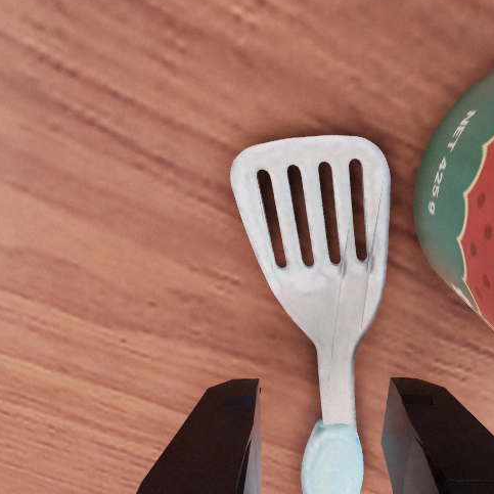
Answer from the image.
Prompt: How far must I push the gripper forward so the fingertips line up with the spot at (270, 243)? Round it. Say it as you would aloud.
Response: Two centimetres.

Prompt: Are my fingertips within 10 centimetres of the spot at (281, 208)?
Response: Yes.

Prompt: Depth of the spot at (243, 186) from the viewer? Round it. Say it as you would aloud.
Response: Nine centimetres.

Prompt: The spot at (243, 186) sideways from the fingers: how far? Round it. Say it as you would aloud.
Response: Two centimetres to the left.

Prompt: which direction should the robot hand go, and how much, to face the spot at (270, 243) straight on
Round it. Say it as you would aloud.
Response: One centimetre to the left / four centimetres up.

